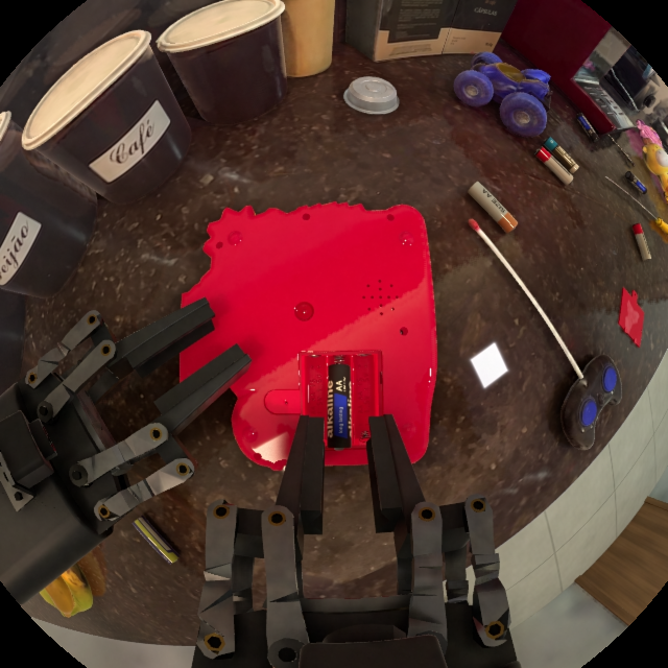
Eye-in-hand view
Looking at the image, how far left or right of the fingertips is the battery seen at [478, 192]? Answer in cm. Roughly is fine. Answer in JSON. Count right as positive.
Answer: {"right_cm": 11}
Is the gap between the fingertips and the dark canister seen at [234, 72] smaller than 10 cm? Answer in JSON.
Answer: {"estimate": false}
Must the jaws be moved left so they line up with the blue toy car seen at [534, 94]? Answer in JSON.
Answer: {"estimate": false}
